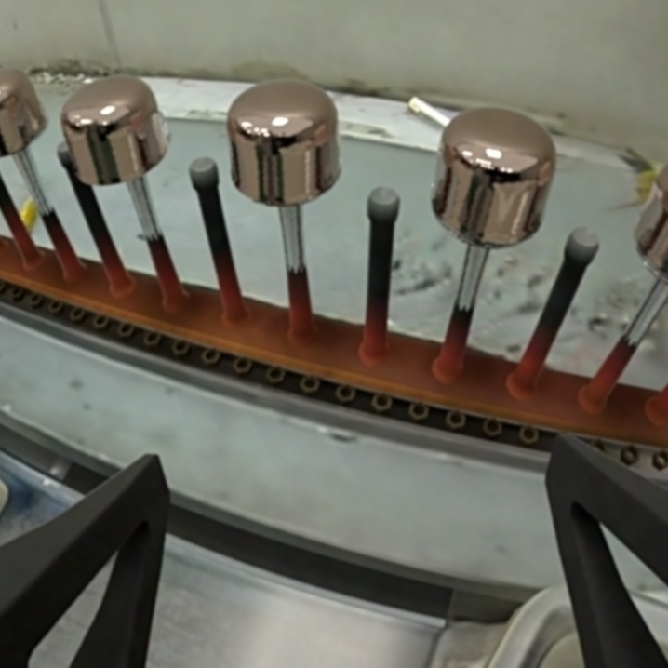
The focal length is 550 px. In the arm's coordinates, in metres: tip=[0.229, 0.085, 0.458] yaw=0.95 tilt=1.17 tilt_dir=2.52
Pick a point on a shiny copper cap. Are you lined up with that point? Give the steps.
Shiny copper cap: pixel (288, 128)
Where the gripper would land if lowered straight down: (349, 636)
Offset right in the image: about -0.023 m
Offset up in the image: about 0.156 m
Image right, in the arm's axes = (cos(yaw), sin(yaw)) = (cos(0.95), sin(0.95)) = (0.582, 0.813)
Image up, in the arm's axes = (-sin(yaw), cos(yaw)) = (-0.813, 0.582)
Move = offset right * image right + offset up * image up = -0.023 * (0.582, 0.813) + 0.156 * (-0.813, 0.582) = (-0.140, 0.072) m
Target = tip + move = (0.229, 0.085) + (-0.140, 0.072) = (0.089, 0.157) m
Distance to move = sqrt((-0.140)^2 + 0.072^2) = 0.157 m
Lined up (within 0.02 m)? 0.157 >= 0.02, so no
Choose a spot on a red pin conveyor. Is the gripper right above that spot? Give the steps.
Red pin conveyor: pixel (563, 401)
Where the gripper would land if lowered straight down: (349, 636)
Offset right in the image: about 0.143 m
Offset up in the image: about 0.120 m
Image right, in the arm's axes = (cos(yaw), sin(yaw)) = (cos(0.95), sin(0.95)) = (0.582, 0.813)
Image up, in the arm's axes = (-sin(yaw), cos(yaw)) = (-0.813, 0.582)
Move = offset right * image right + offset up * image up = 0.143 * (0.582, 0.813) + 0.120 * (-0.813, 0.582) = (-0.014, 0.186) m
Target = tip + move = (0.229, 0.085) + (-0.014, 0.186) = (0.215, 0.271) m
Distance to move = sqrt((-0.014)^2 + 0.186^2) = 0.187 m
Lined up (within 0.02 m)? 0.187 >= 0.02, so no
